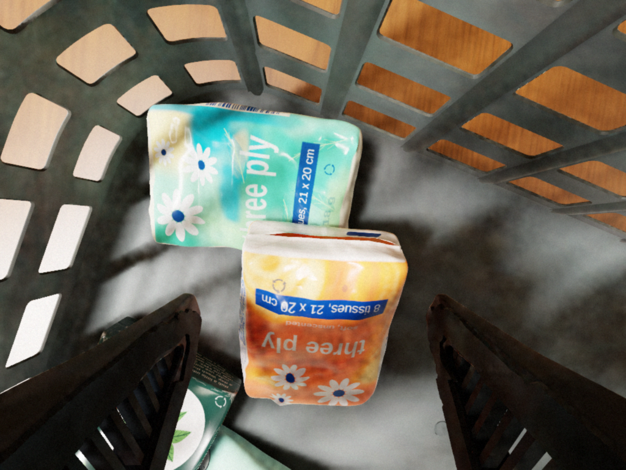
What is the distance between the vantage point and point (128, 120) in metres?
0.11

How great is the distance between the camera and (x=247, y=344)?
10.6 centimetres

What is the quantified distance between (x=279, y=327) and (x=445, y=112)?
8.4 centimetres

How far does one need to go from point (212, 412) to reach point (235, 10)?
13.9 cm

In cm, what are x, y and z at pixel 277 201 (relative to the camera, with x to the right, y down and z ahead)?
(-1.3, -1.2, 10.6)

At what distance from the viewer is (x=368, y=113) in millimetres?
163

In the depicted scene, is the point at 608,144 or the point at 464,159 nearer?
the point at 608,144

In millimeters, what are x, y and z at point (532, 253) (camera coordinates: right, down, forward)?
(107, 9, 145)

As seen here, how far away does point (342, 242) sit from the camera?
9.5cm

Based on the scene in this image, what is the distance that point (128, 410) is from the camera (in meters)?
0.07

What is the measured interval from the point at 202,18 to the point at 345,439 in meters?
0.23

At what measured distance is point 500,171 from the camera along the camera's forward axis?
4.42 inches

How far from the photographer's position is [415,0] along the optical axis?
0.16 meters

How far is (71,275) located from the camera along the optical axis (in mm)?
115

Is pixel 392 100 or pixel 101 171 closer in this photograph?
pixel 392 100

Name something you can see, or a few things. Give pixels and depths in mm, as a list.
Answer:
- orange pack (298, 325): 94 mm
- teal green pack (277, 168): 100 mm

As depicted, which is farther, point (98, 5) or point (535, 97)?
point (535, 97)

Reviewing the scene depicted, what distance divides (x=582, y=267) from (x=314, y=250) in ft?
0.48
